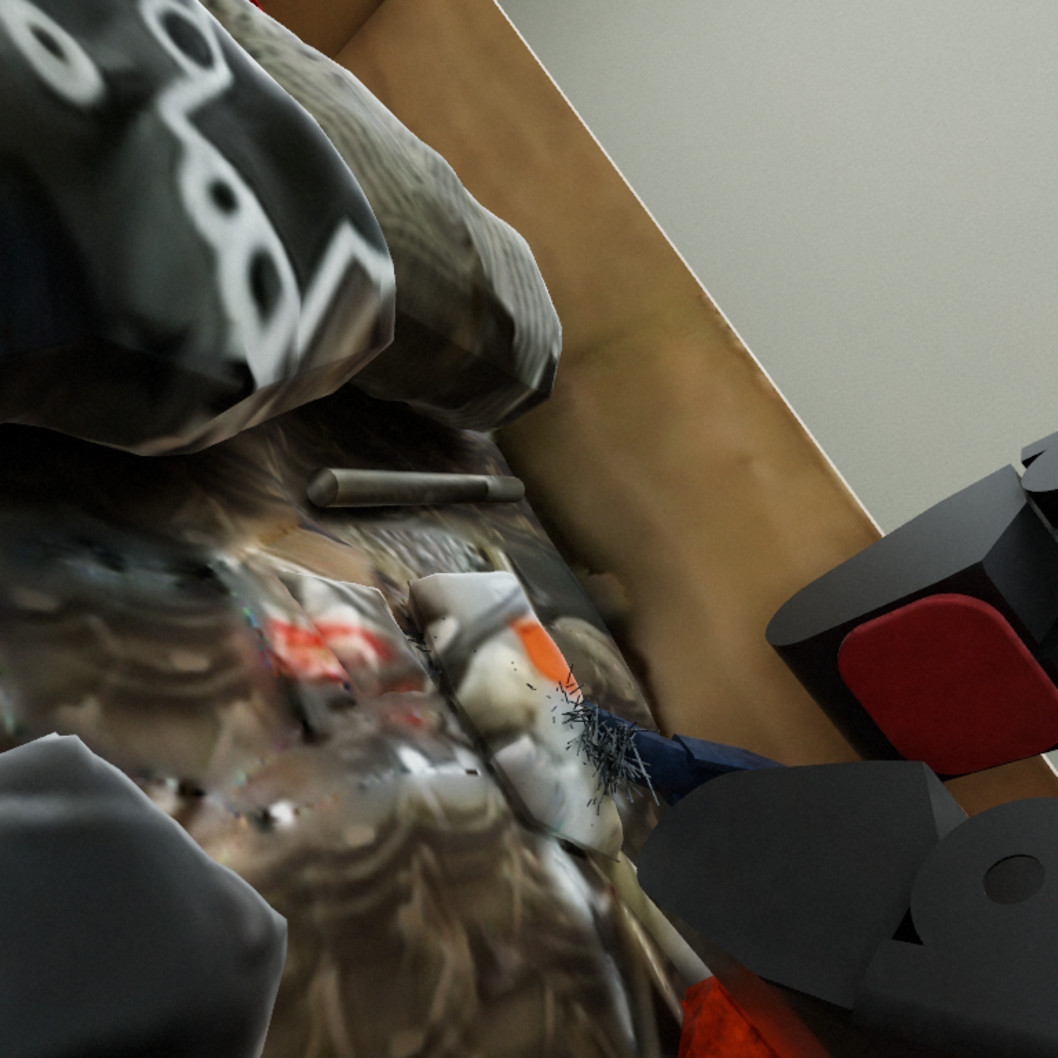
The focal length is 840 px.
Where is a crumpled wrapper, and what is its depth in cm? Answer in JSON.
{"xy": [349, 630], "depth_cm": 13.2}
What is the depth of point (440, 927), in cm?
11.6
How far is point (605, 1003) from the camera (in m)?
0.13
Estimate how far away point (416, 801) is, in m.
0.12
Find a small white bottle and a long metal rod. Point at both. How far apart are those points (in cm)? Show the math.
Small white bottle: pixel (520, 739), depth ≈ 14.1 cm
Long metal rod: pixel (353, 480), depth ≈ 16.8 cm
Offset in the image plane ≈ 5.6 cm
Depth offset = 16.8 − 14.1 = 2.7 cm
Straight-line distance = √(offset in the image plane² + depth offset²) = √(5.6² + 2.7²) = 6.2 cm
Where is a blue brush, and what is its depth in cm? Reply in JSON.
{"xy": [671, 766], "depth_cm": 15.5}
